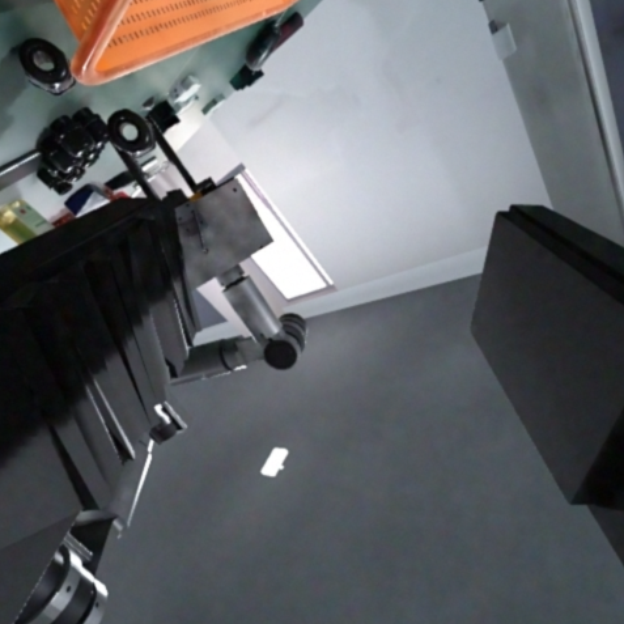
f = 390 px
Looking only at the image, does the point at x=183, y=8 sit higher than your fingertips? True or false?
True.
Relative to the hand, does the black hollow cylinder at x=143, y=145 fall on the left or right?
Left.
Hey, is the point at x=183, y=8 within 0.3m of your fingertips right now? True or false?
False.
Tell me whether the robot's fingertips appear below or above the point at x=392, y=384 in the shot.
Above.
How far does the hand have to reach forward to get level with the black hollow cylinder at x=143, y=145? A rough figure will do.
15in.
